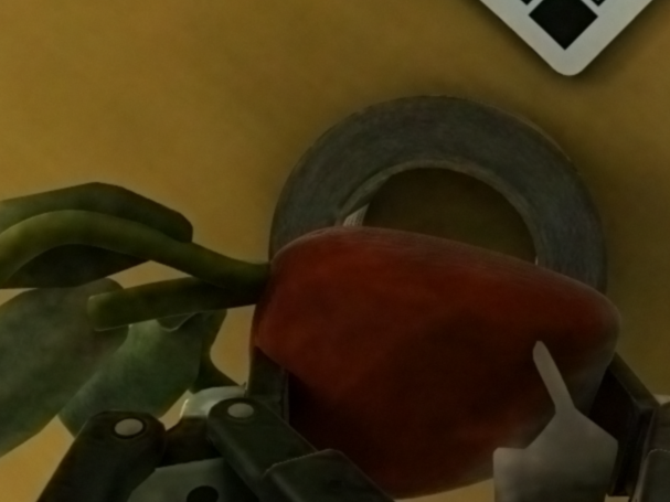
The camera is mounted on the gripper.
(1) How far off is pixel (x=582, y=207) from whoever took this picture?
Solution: about 245 mm
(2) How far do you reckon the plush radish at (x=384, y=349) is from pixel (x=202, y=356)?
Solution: about 93 mm
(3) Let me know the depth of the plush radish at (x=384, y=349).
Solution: about 127 mm
